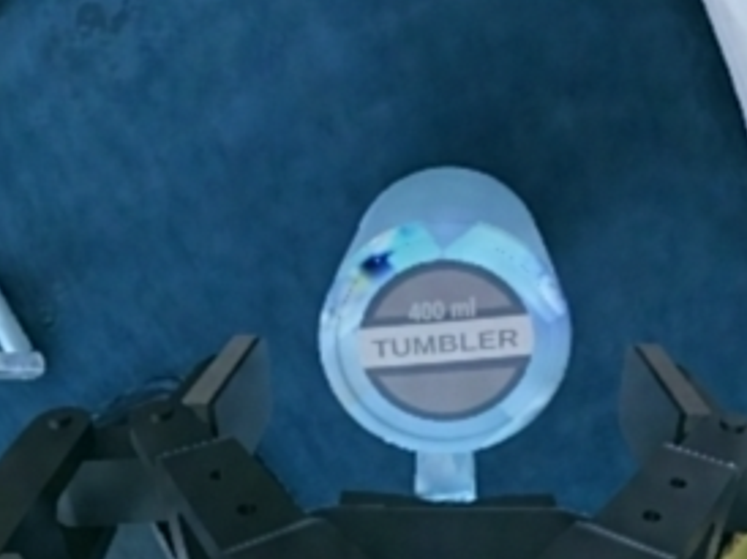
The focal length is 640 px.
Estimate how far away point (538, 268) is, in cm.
15.9
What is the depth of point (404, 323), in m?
0.162
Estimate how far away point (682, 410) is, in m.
0.111
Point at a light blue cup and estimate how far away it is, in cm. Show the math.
Pixel: (432, 339)
Edges: (349, 253), (544, 405)
Apparent span = sqrt((544 - 349)**2 + (405 - 253)**2) = 247 px
True span ~ 6.6 cm
Distance from the camera = focal length * true span / apparent span = 640 * 6.6 / 247 = 17.1 cm
